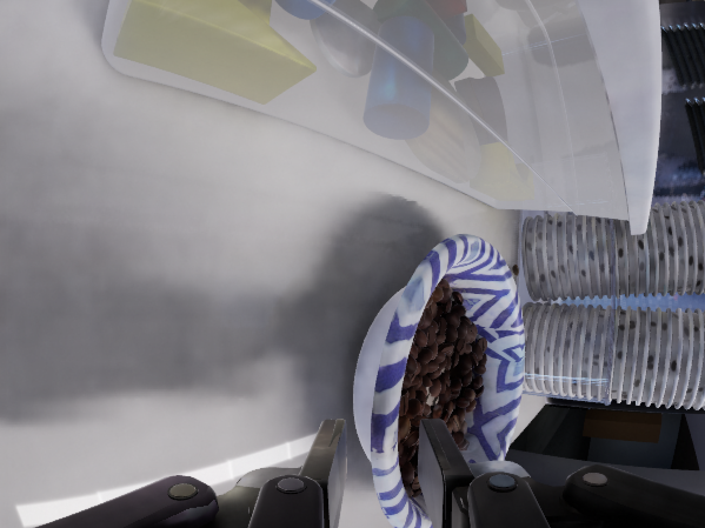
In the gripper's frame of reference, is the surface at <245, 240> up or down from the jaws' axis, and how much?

6.5 cm up

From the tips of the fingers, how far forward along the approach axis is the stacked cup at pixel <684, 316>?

12.6 cm

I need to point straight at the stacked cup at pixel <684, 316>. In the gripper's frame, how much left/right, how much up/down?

25.3 cm to the right / 2.3 cm up

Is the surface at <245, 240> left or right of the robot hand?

left

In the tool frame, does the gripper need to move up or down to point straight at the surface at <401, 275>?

up

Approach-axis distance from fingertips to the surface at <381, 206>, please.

7.1 cm

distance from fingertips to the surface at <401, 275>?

10.0 cm

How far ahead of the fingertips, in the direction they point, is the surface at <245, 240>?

1.6 cm

